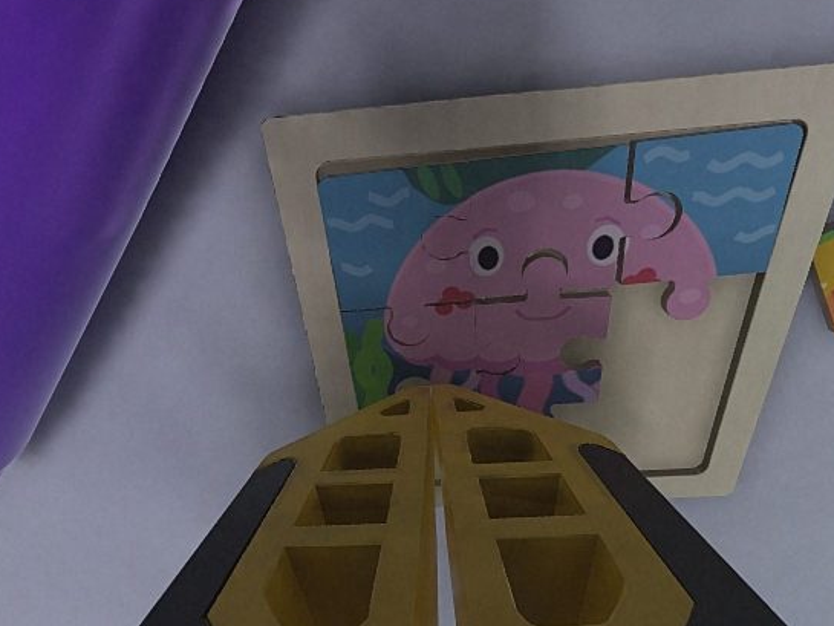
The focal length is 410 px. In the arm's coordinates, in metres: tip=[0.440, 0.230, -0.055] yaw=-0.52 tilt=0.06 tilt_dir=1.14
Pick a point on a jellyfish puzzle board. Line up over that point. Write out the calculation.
Jellyfish puzzle board: pixel (667, 420)
Where the gripper would land: (431, 379)
Error right in the image ≈ 0.060 m
Error up in the image ≈ -0.019 m
Image right, in the arm's axes = (cos(yaw), sin(yaw)) = (cos(-0.52), sin(-0.52)) = (0.868, -0.497)
Image up, in the arm's axes = (-sin(yaw), cos(yaw)) = (0.497, 0.868)
Move = error right * image right + error up * image up = 0.060 * (0.868, -0.497) + (-0.019) * (0.497, 0.868) = (0.043, -0.046) m
New position = tip + move = (0.440, 0.230) + (0.043, -0.046) = (0.483, 0.184) m
Length of the move = sqrt(0.043^2 + (-0.046)^2) = 0.063 m
Lined up to begin with (within 0.02 m)? 0.063 >= 0.02, so no
